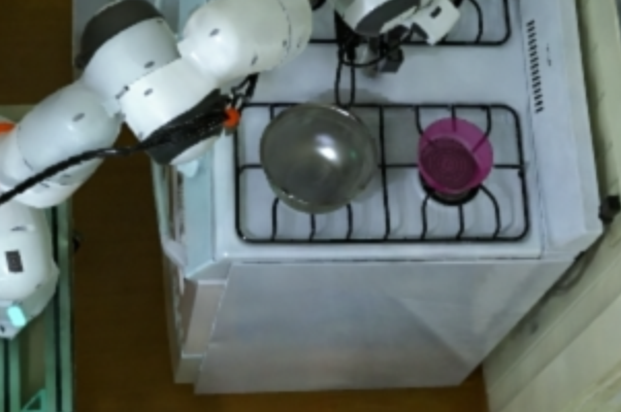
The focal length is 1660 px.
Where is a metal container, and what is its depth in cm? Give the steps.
Pixel: (320, 165)
Opposite edges: (275, 115), (355, 195)
Apparent span = √((355 - 275)² + (195 - 115)²) = 113 px
True span ≈ 17.4 cm
Distance from the camera = focal length × true span / apparent span = 1660 × 17.4 / 113 = 255.6 cm
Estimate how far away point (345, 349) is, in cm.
304.9
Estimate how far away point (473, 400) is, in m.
3.40
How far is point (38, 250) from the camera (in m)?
2.15
